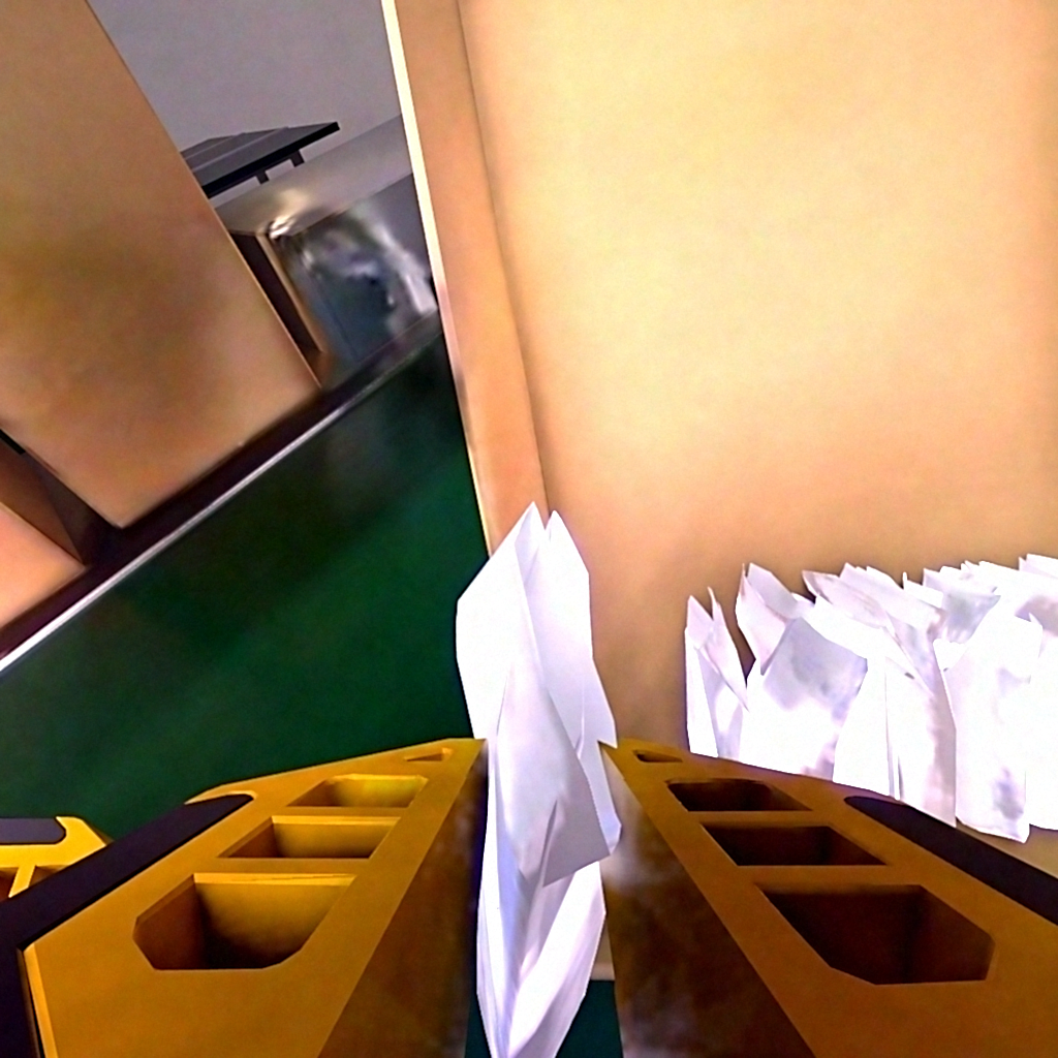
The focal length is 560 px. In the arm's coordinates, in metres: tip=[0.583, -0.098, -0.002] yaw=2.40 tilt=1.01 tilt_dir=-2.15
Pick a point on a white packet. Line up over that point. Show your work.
White packet: at (540, 642)
Where the gripper would land: (542, 779)
Gap right in the image ≈ 0.000 m
Gap up in the image ≈ 0.025 m
Image right, in the arm's axes = (cos(yaw), sin(yaw)) = (cos(2.40), sin(2.40)) = (-0.737, 0.675)
Image up, in the arm's axes = (-sin(yaw), cos(yaw)) = (-0.675, -0.737)
Move = gap right · image right + gap up · image up = 0.000 · (-0.737, 0.675) + 0.025 · (-0.675, -0.737) = (-0.017, -0.018) m
New position = tip + move = (0.583, -0.098) + (-0.017, -0.018) = (0.566, -0.116) m
Distance to move = √((-0.017)² + (-0.018)²) = 0.025 m
Lined up before the move (within 0.02 m)? 0.025 ≥ 0.02, so no
